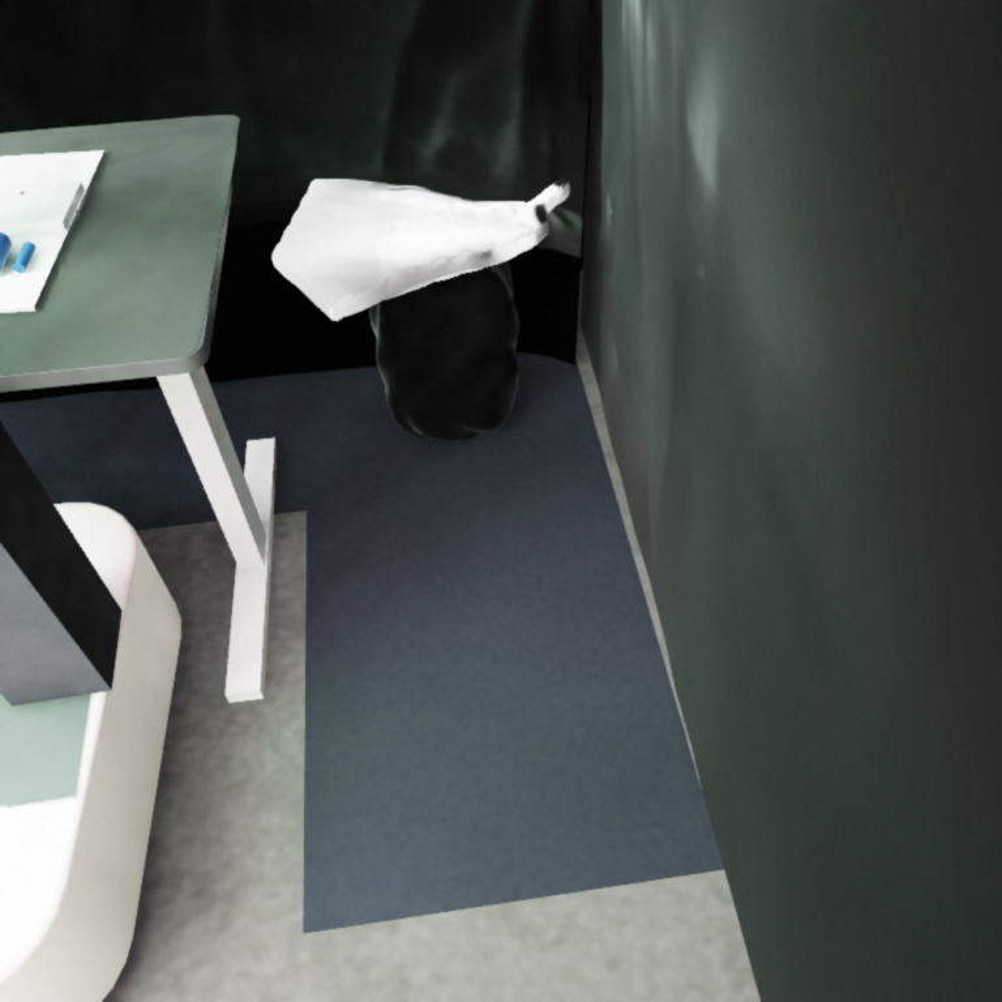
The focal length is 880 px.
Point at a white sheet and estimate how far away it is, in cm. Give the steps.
Position in the image: (349, 262)
Edge pixels: (273, 249), (528, 249)
Size in pixels = 528 - 273 = 255 px
Actual size ≈ 44.7 cm
Depth = focal length · actual size / size in pixels = 880 · 44.7 / 255 = 154.3 cm
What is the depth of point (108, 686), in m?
1.27
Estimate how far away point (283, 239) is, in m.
1.54
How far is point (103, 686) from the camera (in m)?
1.27
